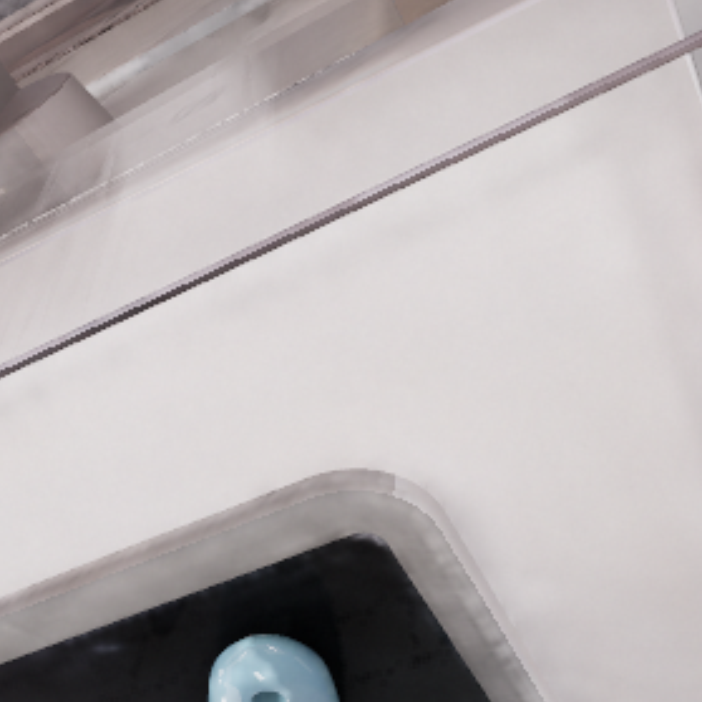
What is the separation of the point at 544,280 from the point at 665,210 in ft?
0.05

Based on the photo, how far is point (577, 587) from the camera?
14.5 cm

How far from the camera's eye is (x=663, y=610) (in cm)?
14.8

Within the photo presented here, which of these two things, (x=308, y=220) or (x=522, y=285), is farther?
(x=522, y=285)

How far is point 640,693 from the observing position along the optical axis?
15.7cm

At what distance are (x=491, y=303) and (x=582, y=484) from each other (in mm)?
31

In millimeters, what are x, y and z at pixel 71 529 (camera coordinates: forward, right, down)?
(138, -39, 25)

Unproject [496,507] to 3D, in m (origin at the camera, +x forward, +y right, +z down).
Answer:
(0.137, 0.020, 0.021)

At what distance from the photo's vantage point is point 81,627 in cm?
14.2

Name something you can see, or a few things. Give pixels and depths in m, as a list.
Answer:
- slotted spatula [273, 690]: 0.134 m

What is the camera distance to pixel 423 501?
0.437 ft

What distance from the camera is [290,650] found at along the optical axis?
5.22 inches

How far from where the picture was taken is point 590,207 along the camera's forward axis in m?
0.11

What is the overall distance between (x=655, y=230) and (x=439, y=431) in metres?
0.04

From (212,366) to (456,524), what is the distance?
0.04m

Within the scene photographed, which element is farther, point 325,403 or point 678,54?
point 325,403

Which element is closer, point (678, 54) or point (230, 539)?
point (678, 54)

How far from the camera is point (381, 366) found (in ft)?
0.41
